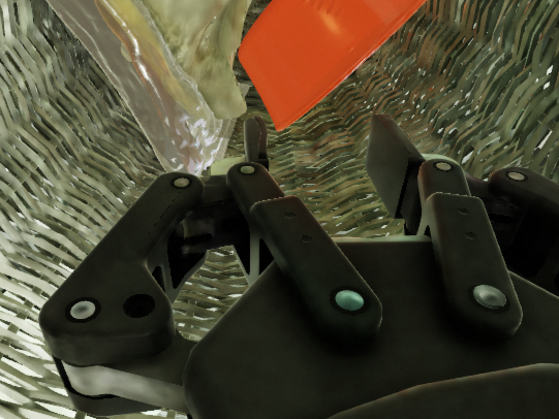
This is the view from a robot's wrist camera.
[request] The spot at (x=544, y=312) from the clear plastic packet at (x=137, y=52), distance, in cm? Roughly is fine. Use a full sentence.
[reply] In the real scene, the spot at (x=544, y=312) and the clear plastic packet at (x=137, y=52) are separated by 19 cm, point to point.
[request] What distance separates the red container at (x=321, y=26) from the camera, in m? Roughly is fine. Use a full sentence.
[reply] The range from the camera to the red container at (x=321, y=26) is 0.19 m.
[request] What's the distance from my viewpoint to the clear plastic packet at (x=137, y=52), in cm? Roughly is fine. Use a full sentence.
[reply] Along the camera's viewing axis, the clear plastic packet at (x=137, y=52) is 20 cm out.
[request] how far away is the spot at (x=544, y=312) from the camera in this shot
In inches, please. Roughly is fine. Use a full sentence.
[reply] Relative to the camera, the spot at (x=544, y=312) sits at a depth of 3 in.
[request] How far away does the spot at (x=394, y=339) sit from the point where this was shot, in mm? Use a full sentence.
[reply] The estimated depth of the spot at (x=394, y=339) from the camera is 77 mm.
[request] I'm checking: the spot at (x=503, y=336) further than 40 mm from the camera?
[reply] yes
